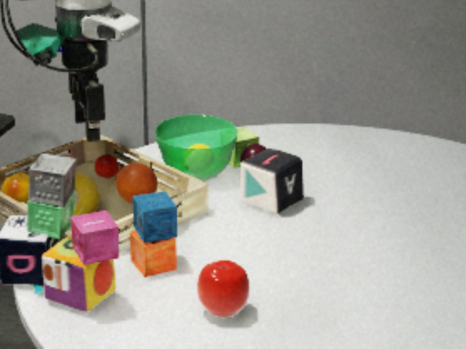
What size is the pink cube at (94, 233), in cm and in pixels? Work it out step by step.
True size ≈ 7.0 cm
Edge pixels: (91, 214), (99, 261)
Apparent size = sqrt((99 - 91)^2 + (261 - 214)^2) = 48 px
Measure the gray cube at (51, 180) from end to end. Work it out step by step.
True size ≈ 7.6 cm
Edge pixels: (48, 205), (55, 155)
Apparent size = sqrt((55 - 48)^2 + (205 - 155)^2) = 50 px
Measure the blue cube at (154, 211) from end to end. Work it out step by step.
True size ≈ 7.6 cm
Edge pixels: (153, 192), (156, 240)
Apparent size = sqrt((156 - 153)^2 + (240 - 192)^2) = 48 px
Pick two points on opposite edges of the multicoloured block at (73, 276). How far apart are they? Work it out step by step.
True size ≈ 11.3 cm
Edge pixels: (41, 258), (108, 295)
Apparent size = sqrt((108 - 41)^2 + (295 - 258)^2) = 77 px
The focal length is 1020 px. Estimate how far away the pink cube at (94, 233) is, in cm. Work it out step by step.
Depth = focal length * true size / apparent size = 1020 * 7.0 / 48 = 148.8 cm
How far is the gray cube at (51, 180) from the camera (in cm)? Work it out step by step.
Depth = focal length * true size / apparent size = 1020 * 7.6 / 50 = 155.0 cm
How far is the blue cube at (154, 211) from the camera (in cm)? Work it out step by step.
Depth = focal length * true size / apparent size = 1020 * 7.6 / 48 = 161.5 cm
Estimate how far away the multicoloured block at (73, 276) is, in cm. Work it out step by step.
Depth = focal length * true size / apparent size = 1020 * 11.3 / 77 = 149.7 cm
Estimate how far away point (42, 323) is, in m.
1.442
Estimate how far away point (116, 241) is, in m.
1.427
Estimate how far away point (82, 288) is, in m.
1.440
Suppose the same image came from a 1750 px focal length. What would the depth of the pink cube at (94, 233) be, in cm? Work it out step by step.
Depth = focal length * true size / apparent size = 1750 * 7.0 / 48 = 255.2 cm
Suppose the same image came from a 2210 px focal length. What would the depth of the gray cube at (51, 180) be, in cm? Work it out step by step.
Depth = focal length * true size / apparent size = 2210 * 7.6 / 50 = 335.9 cm
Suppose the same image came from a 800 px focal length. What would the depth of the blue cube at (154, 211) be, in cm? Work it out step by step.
Depth = focal length * true size / apparent size = 800 * 7.6 / 48 = 126.7 cm
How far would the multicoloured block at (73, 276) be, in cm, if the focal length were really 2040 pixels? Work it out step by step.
Depth = focal length * true size / apparent size = 2040 * 11.3 / 77 = 299.4 cm
